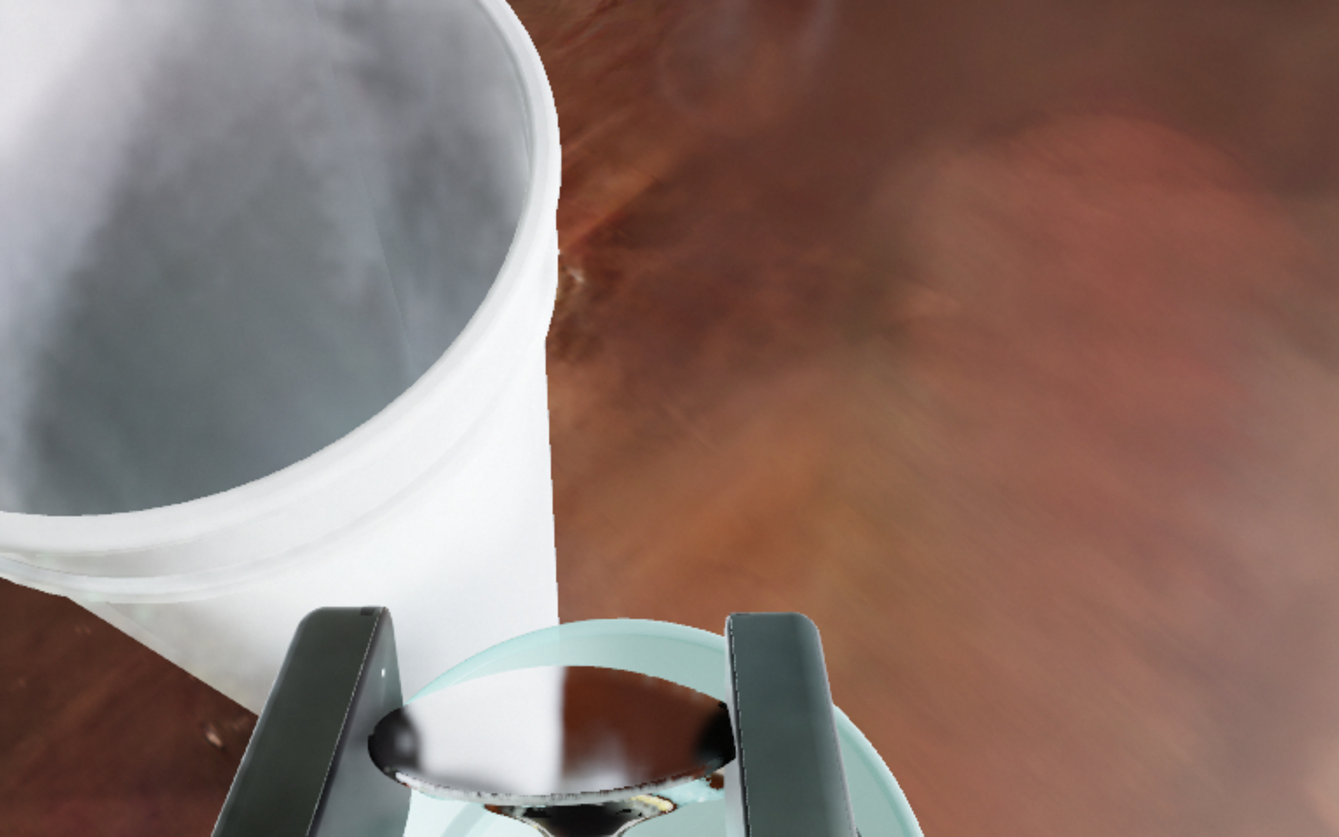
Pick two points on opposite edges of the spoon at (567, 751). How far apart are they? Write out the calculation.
Real span ≈ 2.4 cm
Edges: (368, 751), (735, 751)
Span in pixels = 735 − 368 = 367 px
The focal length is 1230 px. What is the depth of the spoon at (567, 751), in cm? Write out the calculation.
Distance = focal length × real span ÷ span in pixels = 1230 × 2.4 ÷ 367 = 8.0 cm
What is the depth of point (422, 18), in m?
0.163
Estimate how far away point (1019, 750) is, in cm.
30.9
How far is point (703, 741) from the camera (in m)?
0.082
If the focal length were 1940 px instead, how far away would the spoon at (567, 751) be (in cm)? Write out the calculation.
Distance = focal length × real span ÷ span in pixels = 1940 × 2.4 ÷ 367 = 12.7 cm
